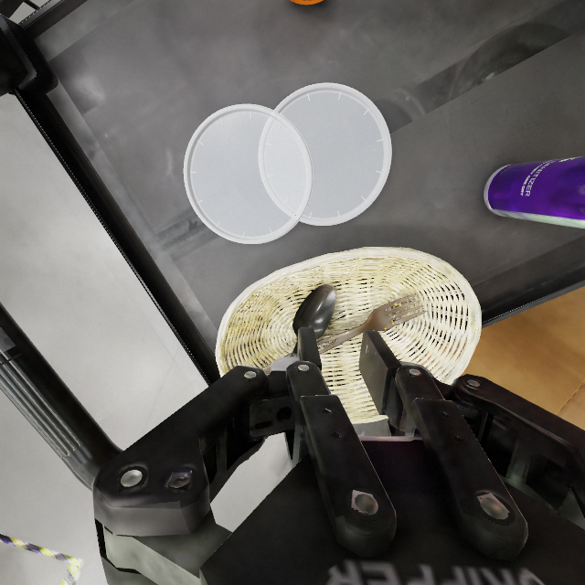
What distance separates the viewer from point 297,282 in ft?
1.049

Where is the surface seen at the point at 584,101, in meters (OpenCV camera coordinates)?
(0.249, -0.162, 0.292)

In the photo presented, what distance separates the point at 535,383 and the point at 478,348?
0.166m

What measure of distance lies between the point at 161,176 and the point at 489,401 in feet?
1.040

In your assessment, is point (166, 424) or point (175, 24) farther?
point (175, 24)

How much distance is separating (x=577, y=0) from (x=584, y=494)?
372 mm

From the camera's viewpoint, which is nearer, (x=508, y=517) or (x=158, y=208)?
(x=508, y=517)

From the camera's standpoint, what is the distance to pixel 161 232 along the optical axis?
338 mm

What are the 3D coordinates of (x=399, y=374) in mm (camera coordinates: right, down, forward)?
(38, 29, 120)

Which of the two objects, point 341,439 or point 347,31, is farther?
point 347,31

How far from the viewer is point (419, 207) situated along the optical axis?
322 mm

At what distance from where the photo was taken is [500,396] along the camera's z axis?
0.362ft

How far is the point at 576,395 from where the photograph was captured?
49.3cm

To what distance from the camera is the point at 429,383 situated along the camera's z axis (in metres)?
0.115

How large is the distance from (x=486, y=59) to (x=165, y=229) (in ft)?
1.047

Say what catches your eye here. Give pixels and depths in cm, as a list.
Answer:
- purple pump bottle [561,196]: 21.8 cm
- fork [381,320]: 33.8 cm

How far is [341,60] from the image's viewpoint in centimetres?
28.9

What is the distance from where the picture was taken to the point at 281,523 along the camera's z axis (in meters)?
0.067
